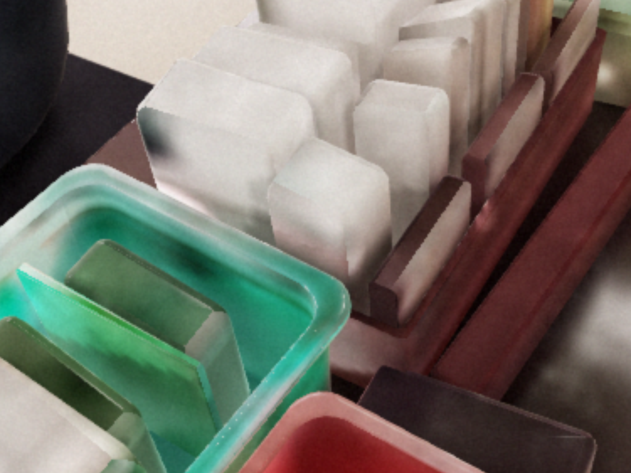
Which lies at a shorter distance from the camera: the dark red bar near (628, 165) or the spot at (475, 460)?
The spot at (475, 460) is closer to the camera.

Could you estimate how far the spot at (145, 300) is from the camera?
23.6 cm or so.

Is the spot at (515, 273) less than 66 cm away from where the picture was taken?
Yes.

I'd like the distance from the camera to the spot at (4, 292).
It's 24.9 cm away.

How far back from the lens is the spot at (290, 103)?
Estimated at 23.8 cm.

